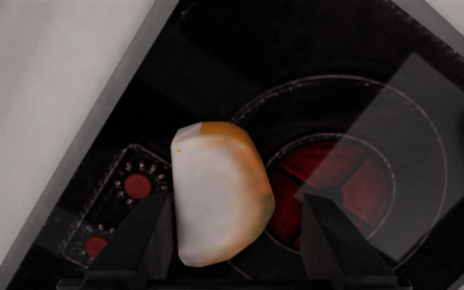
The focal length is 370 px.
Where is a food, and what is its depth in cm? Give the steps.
Position in the image: (209, 229)
Endpoints: (218, 121), (228, 259)
Size in the image = √((228 − 218)² + (259 − 121)²) = 138 px
Actual size ≈ 5.6 cm
Depth = focal length × actual size / size in the image = 370 × 5.6 / 138 = 15.0 cm
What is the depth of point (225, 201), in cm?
14.0
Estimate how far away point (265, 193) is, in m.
0.139
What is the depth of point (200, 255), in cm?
14.9
